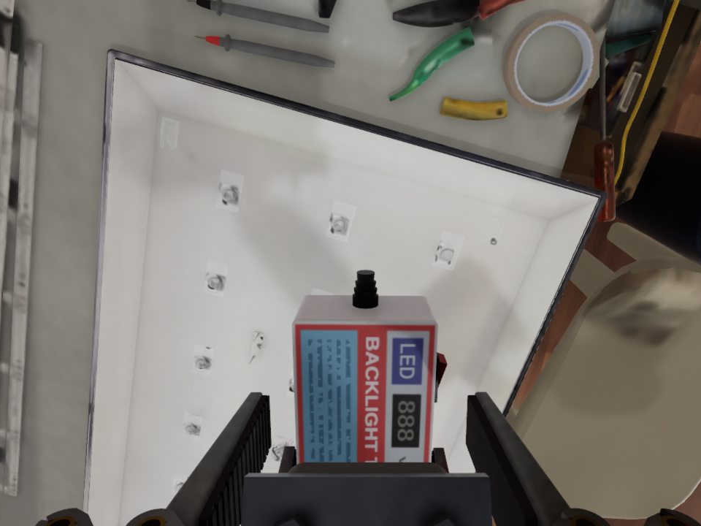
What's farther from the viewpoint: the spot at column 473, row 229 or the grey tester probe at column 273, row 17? the spot at column 473, row 229
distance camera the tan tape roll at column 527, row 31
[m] 0.419 m
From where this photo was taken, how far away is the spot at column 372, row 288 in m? 0.183 m
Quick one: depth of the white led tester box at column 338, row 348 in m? 0.174 m
